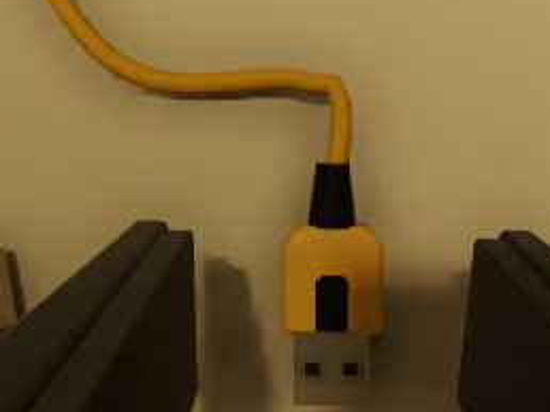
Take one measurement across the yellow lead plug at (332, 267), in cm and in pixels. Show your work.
Physical size ≈ 3.9 cm
Edge pixels: (332, 162), (332, 405)
Apparent size = 405 - 162 = 243 px
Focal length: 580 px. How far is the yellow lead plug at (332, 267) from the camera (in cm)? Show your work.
Depth = focal length * physical size / apparent size = 580 * 3.9 / 243 = 9.3 cm
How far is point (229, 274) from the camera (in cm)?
9.8
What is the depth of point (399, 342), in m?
0.099
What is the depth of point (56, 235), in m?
0.097
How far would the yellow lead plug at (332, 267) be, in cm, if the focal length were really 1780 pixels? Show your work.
Depth = focal length * physical size / apparent size = 1780 * 3.9 / 243 = 28.6 cm
